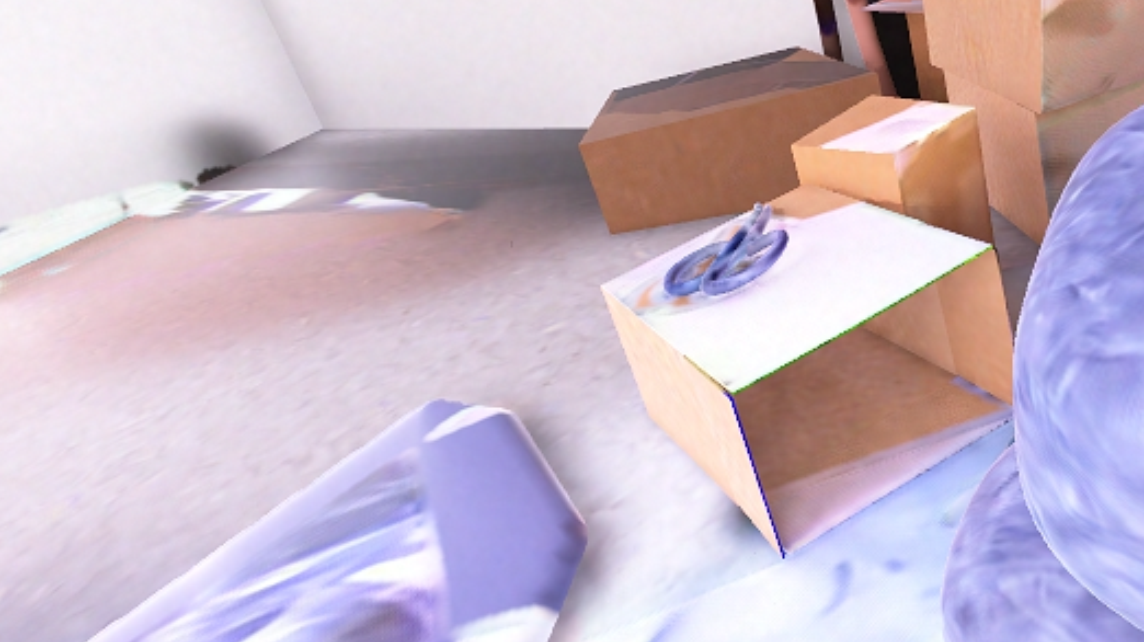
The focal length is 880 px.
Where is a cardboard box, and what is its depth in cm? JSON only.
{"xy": [895, 356], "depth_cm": 108.0}
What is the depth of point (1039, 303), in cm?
41.4
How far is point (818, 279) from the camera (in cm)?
89.3
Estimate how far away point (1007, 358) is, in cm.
90.5
